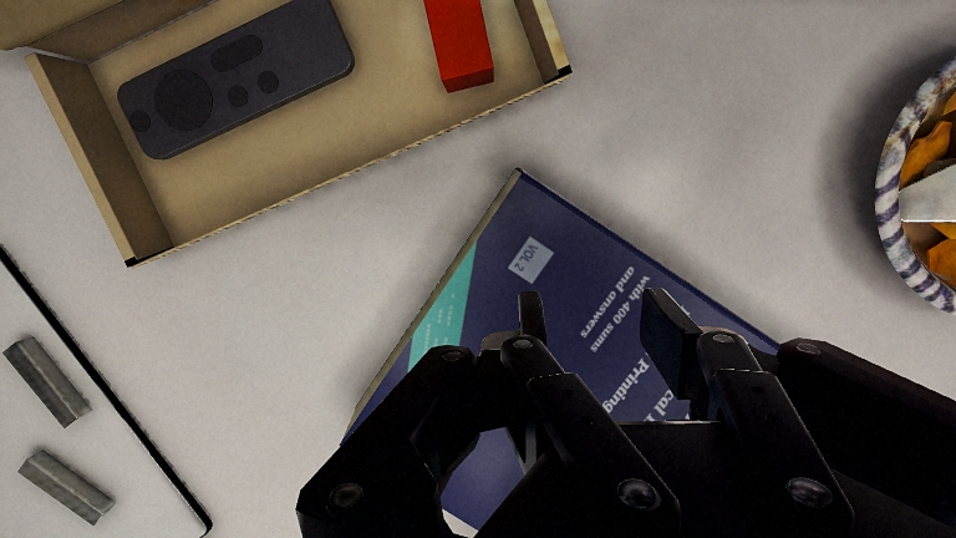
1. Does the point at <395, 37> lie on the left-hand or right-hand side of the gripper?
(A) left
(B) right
(A) left
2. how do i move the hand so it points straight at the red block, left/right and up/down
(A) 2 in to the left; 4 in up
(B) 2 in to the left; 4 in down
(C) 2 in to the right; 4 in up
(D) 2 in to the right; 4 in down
(A) 2 in to the left; 4 in up
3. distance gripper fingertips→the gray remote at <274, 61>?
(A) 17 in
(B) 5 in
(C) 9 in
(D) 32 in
(C) 9 in
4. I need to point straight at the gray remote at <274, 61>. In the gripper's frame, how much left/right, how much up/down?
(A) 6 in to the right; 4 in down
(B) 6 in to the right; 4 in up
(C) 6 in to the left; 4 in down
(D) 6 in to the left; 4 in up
(D) 6 in to the left; 4 in up
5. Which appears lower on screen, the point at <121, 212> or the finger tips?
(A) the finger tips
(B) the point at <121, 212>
(A) the finger tips
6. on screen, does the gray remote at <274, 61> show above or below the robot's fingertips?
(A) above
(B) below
(A) above
